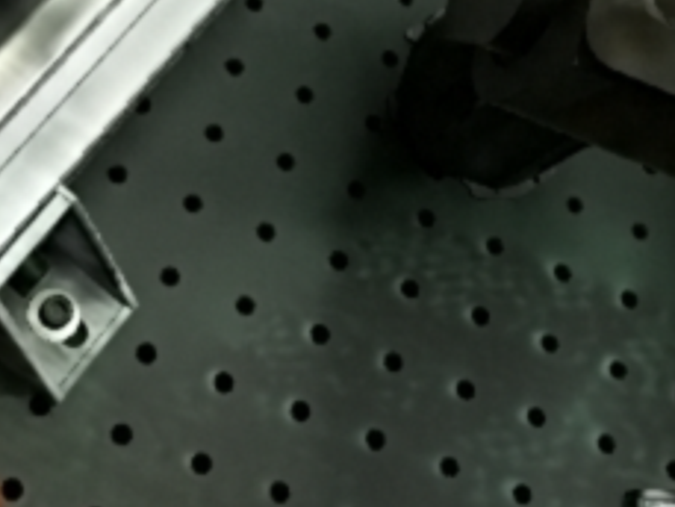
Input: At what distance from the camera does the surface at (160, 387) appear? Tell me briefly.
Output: About 15.7 inches from the camera.
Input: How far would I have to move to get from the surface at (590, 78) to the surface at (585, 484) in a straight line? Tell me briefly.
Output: The distance is about 6.4 inches.
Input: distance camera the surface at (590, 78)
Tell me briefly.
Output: About 13.0 inches.
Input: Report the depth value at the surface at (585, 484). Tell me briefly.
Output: It's roughly 17.5 inches from the lens.
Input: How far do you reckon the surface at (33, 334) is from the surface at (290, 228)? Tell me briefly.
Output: I'd say 3.6 inches.
